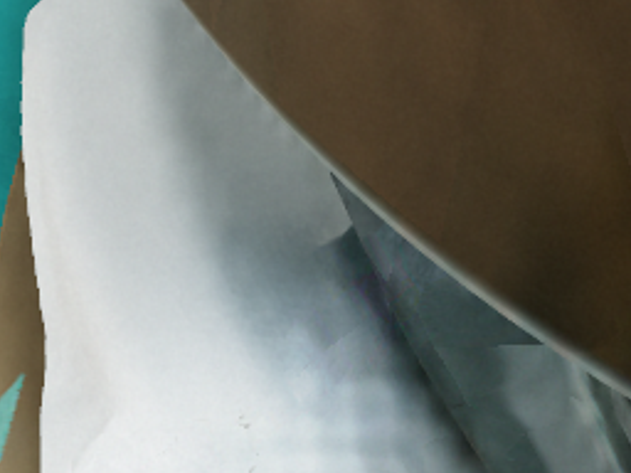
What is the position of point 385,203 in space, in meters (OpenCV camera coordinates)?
(0.008, -0.004, 0.524)

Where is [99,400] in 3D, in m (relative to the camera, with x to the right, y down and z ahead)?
(-0.028, 0.022, 0.643)

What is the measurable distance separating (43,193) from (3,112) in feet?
0.43

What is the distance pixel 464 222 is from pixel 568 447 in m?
0.10

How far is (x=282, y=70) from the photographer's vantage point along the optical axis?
1.736 ft

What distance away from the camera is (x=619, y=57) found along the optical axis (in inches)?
18.83

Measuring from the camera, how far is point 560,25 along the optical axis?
0.48m

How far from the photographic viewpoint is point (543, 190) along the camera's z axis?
0.50 metres

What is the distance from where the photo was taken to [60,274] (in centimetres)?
65.7

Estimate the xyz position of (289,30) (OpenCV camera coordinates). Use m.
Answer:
(-0.003, -0.022, 0.524)

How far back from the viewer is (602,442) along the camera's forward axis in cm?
60.7

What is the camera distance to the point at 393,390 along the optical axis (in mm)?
619

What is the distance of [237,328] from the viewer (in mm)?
629

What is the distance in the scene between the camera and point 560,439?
60.6cm
